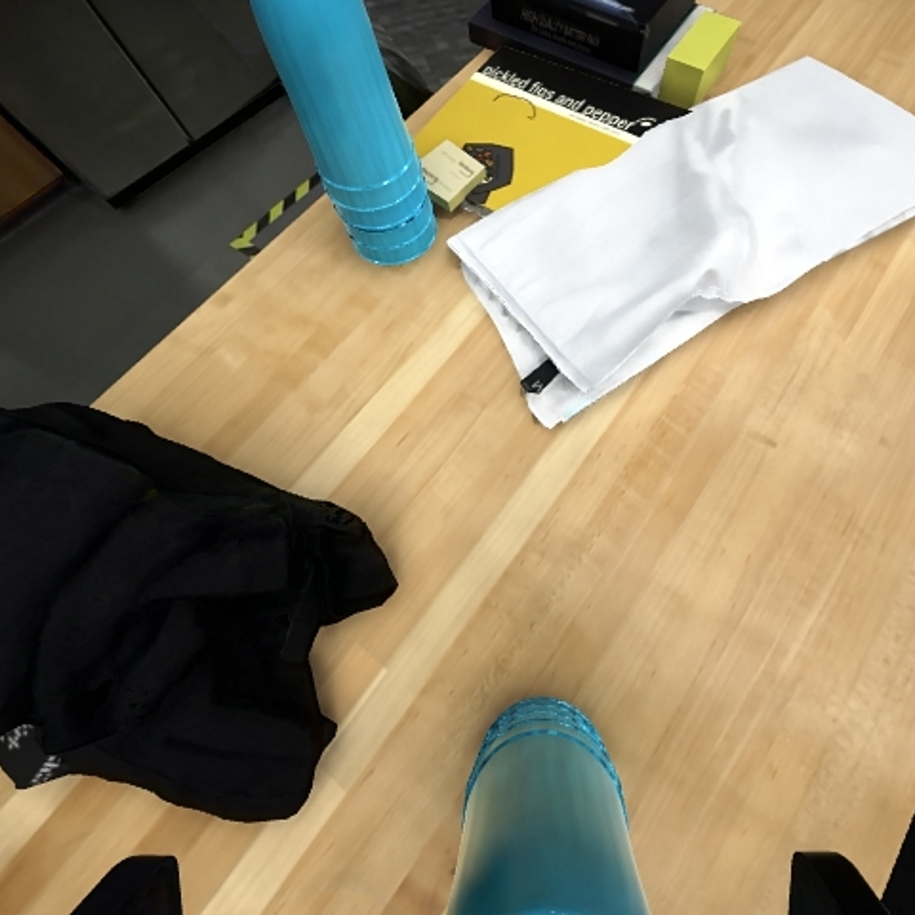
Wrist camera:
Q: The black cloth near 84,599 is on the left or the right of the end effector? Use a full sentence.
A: The side of the gripper that the black cloth near 84,599 is on is the left.
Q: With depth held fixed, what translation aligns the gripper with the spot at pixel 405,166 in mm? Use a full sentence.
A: Getting the TCP in line with the spot at pixel 405,166 takes 78 mm to the left and 242 mm up.
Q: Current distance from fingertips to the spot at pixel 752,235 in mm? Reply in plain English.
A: Straight-line range from the fingertips to the spot at pixel 752,235: 358 mm.
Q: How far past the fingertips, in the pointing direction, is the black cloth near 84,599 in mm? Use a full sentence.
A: The along-axis distance from the fingertips to the black cloth near 84,599 works out to 105 mm.
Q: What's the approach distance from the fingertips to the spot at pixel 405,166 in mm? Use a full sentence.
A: The approach depth from the fingertips to the spot at pixel 405,166 is about 260 mm.
